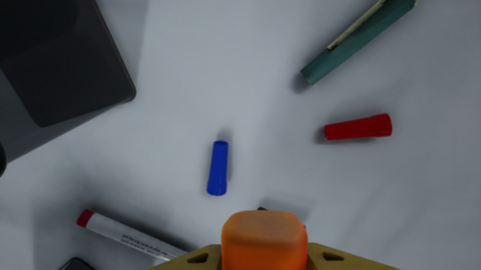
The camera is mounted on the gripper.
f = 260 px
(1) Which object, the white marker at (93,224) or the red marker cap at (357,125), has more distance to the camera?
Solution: The white marker
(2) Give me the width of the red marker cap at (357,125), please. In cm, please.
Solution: 1.1 centimetres
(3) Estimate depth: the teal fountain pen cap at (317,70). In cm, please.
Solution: 14.0 centimetres
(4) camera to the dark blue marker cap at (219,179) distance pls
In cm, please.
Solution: 17.0 centimetres
